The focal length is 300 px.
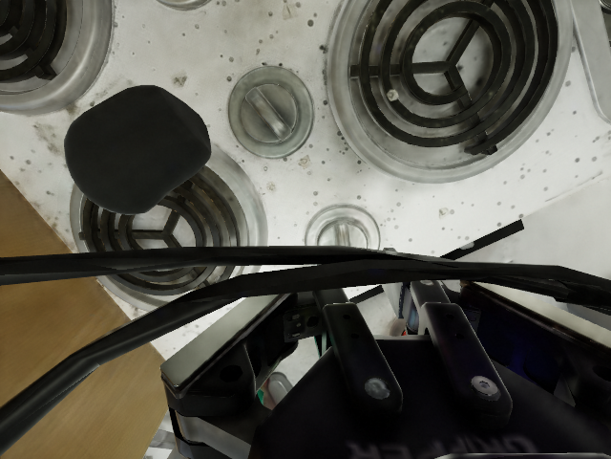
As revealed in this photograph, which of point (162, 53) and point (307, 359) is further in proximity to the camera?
point (307, 359)

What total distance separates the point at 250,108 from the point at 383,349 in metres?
0.15

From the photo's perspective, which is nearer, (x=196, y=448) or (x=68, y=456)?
(x=196, y=448)

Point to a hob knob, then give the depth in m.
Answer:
[259,108], 0.168 m

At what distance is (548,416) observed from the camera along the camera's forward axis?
0.07 meters

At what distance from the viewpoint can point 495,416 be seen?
0.07m

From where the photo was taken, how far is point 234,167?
7.54 inches

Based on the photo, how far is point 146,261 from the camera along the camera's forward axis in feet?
0.17

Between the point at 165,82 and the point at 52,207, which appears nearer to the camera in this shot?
the point at 165,82

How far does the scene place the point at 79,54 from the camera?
0.559 feet

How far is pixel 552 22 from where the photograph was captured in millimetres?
152

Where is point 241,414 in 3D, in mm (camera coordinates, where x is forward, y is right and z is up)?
(77, -17, -48)

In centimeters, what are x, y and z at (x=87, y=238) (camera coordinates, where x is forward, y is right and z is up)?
(19.8, -14.4, -0.6)

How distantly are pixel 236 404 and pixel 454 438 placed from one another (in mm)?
51

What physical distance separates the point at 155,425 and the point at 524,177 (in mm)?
308

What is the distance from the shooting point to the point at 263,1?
16.8 cm

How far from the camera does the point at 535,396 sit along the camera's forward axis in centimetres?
7.5

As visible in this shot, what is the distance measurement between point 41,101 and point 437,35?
0.767 ft
